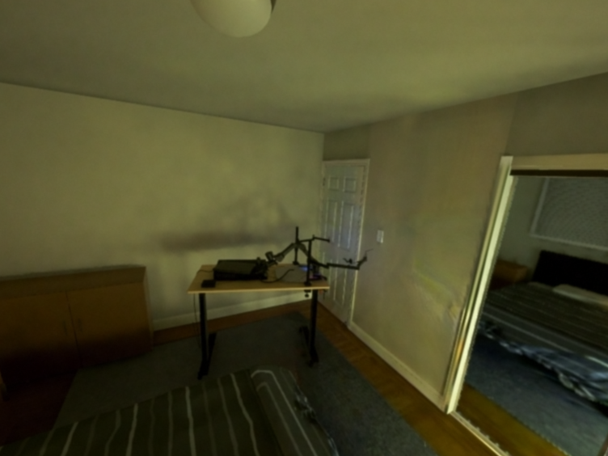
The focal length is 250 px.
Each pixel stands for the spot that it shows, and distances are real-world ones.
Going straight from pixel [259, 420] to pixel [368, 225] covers 2.04 metres.
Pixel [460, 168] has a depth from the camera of 1.88 metres.
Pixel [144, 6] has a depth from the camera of 1.03 metres.
